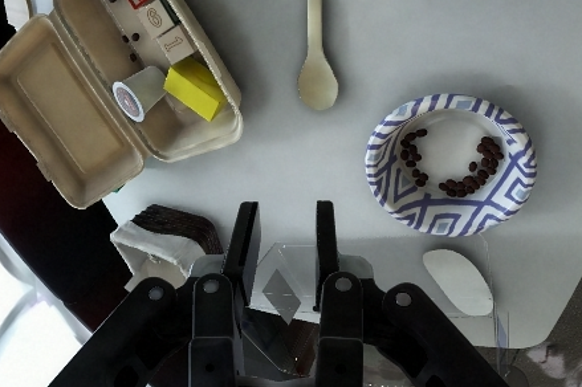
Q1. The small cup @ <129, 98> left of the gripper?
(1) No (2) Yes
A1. (2) Yes

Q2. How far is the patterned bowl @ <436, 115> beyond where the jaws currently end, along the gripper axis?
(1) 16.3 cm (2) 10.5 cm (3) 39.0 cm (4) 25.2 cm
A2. (1) 16.3 cm

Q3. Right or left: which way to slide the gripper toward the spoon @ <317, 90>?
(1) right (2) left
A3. (1) right

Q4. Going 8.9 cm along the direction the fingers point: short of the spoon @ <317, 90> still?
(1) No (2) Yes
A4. (2) Yes

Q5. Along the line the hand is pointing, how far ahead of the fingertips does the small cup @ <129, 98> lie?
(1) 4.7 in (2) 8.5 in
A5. (2) 8.5 in

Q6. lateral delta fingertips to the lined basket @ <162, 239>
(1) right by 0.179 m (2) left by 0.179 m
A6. (2) left by 0.179 m

